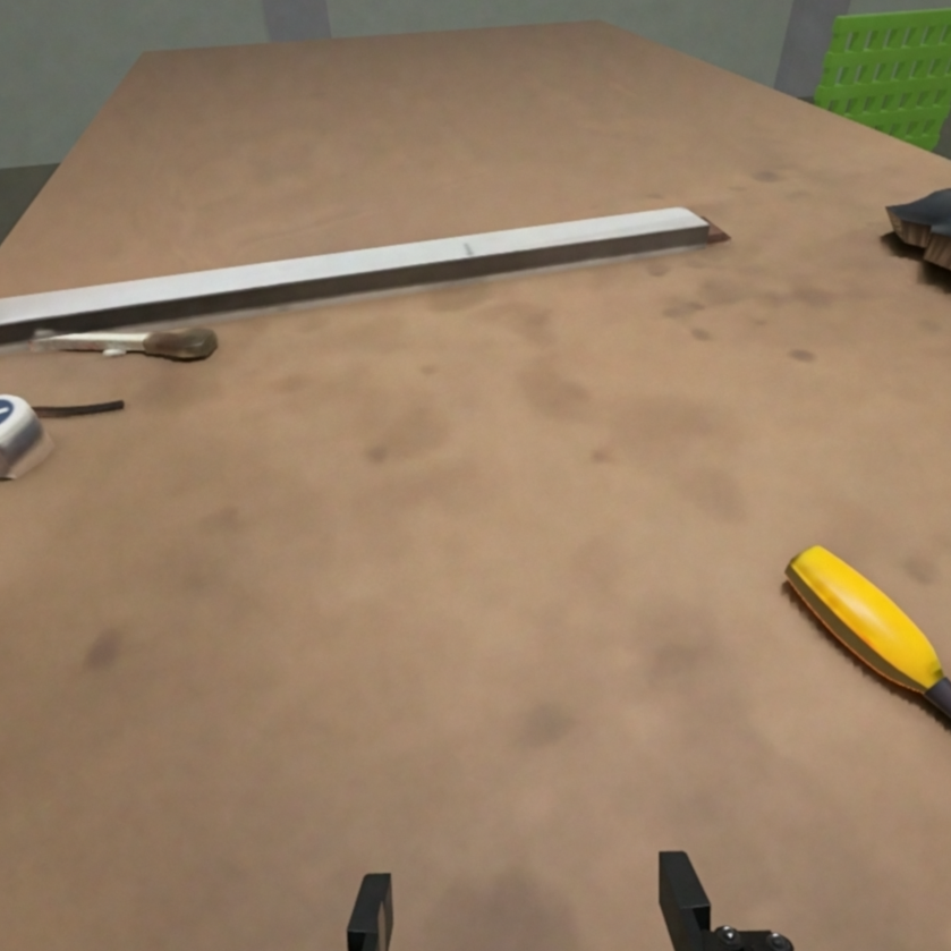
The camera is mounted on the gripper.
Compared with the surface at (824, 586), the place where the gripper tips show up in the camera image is lower.
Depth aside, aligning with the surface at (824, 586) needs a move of 6.5 inches to the right and 1.2 inches up.
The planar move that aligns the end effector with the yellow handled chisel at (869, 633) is 7.0 inches to the right and 0.5 inches up.
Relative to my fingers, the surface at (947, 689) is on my right.
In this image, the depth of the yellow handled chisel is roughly 12.9 inches.
